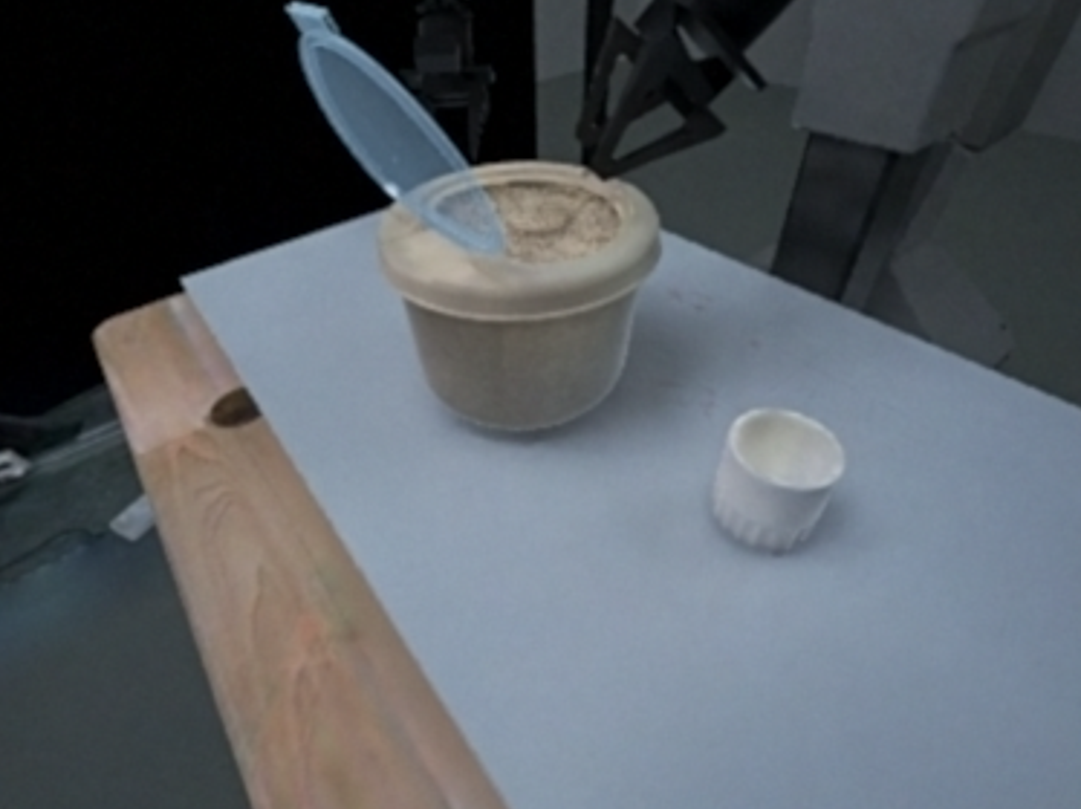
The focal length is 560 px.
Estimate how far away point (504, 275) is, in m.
0.332
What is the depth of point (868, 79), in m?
0.680
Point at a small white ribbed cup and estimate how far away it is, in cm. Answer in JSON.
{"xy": [764, 483], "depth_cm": 31.7}
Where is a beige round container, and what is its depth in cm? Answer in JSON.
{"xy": [455, 281], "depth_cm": 33.7}
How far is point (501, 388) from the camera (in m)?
0.392
